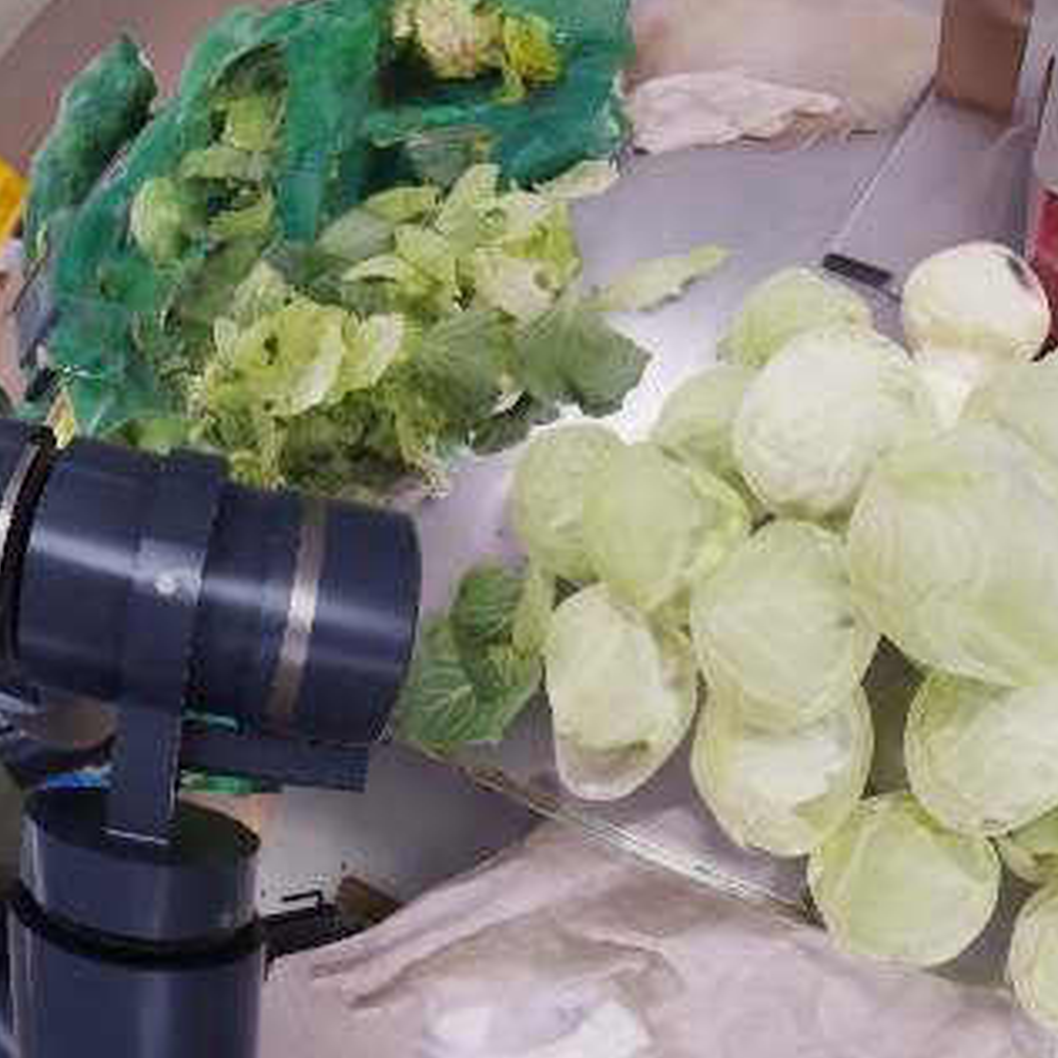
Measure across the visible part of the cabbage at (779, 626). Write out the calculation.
Physical span ≈ 10.9 cm
Edge pixels: (746, 542), (816, 717)
Span in pixels = √((816 − 746)² + (717 − 542)²) = 188 px
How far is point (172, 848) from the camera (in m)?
0.168
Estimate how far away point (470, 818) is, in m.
1.067
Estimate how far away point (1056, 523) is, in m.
0.289
